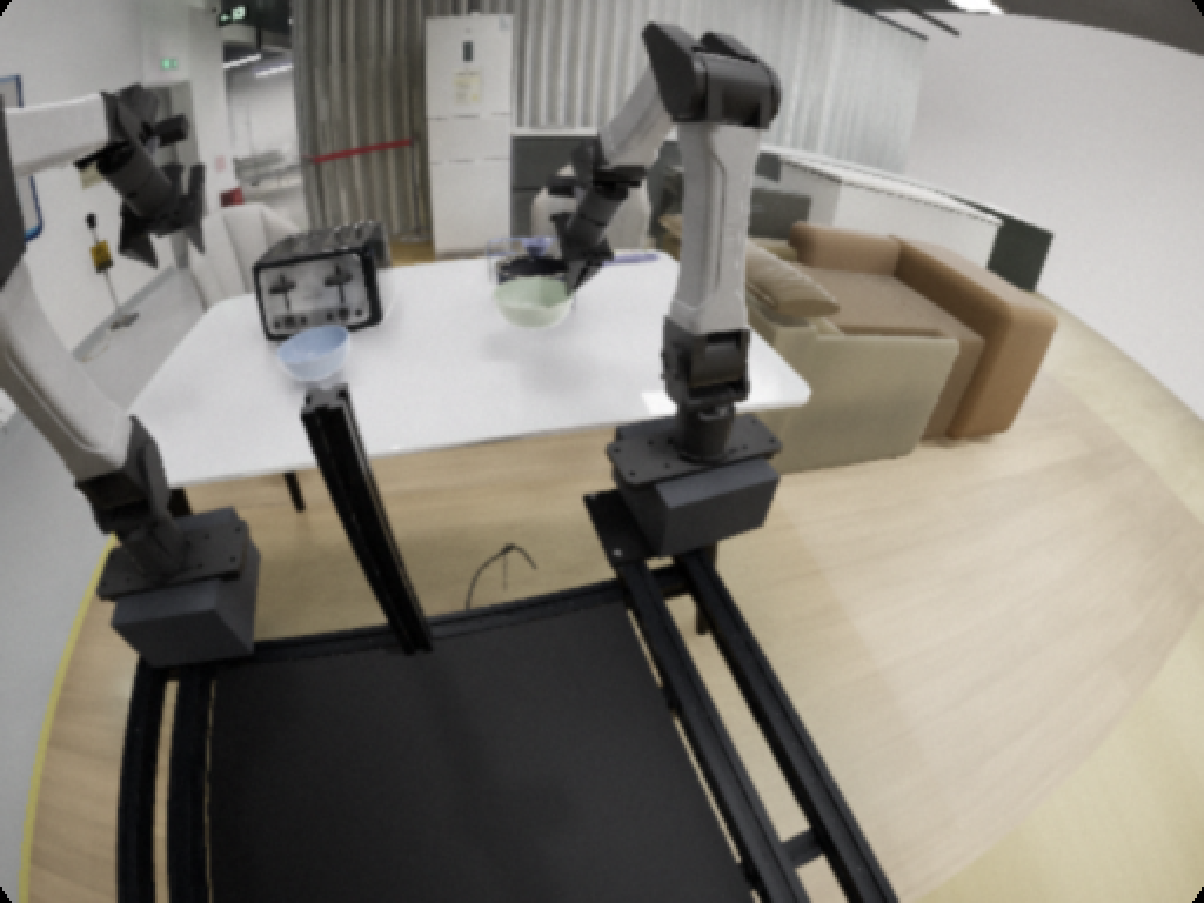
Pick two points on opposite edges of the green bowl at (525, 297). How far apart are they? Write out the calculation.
Real span ≈ 12.1 cm
Edge pixels: (493, 303), (573, 303)
Apparent span = 573 - 493 = 80 px
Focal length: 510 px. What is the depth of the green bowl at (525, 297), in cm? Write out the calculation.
Distance = focal length · real span / apparent span = 510 · 12.1 / 80 = 77.1 cm
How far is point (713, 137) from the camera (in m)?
0.363
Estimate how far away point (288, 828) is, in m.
0.311
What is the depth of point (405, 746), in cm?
39.8
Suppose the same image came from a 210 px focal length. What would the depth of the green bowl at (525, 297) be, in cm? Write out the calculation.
Distance = focal length · real span / apparent span = 210 · 12.1 / 80 = 31.8 cm
